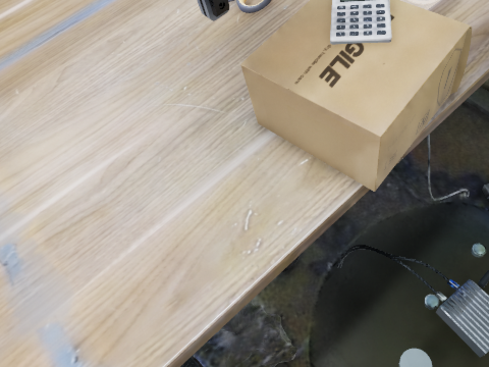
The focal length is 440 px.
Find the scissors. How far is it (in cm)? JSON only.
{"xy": [243, 6], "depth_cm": 56.6}
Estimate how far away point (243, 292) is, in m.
0.38
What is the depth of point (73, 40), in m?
0.58
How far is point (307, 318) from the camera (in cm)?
121.5
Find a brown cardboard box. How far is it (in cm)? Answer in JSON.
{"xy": [296, 65], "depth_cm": 38.9}
